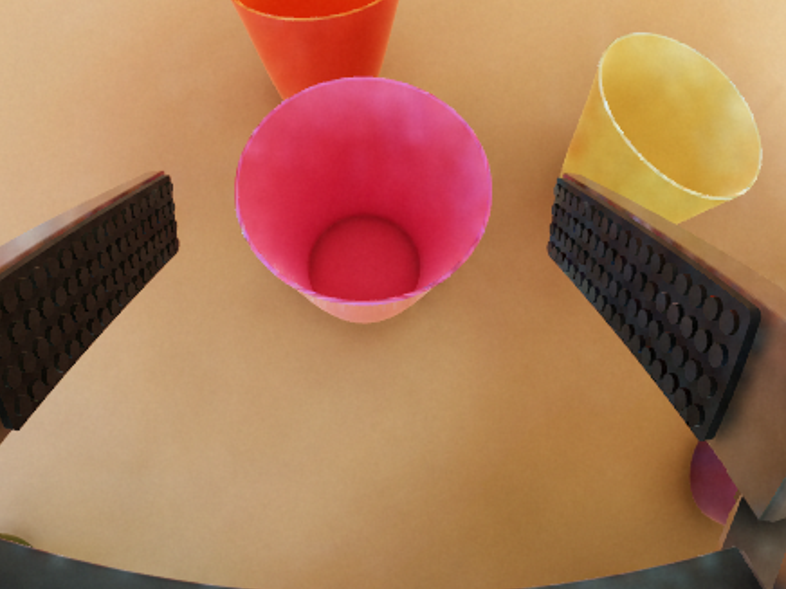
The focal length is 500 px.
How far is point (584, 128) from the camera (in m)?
0.178
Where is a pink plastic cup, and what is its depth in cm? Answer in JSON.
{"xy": [384, 209], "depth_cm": 22.4}
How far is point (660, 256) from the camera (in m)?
0.067
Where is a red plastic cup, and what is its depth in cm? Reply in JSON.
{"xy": [301, 8], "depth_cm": 23.4}
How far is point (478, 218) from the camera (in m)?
0.147
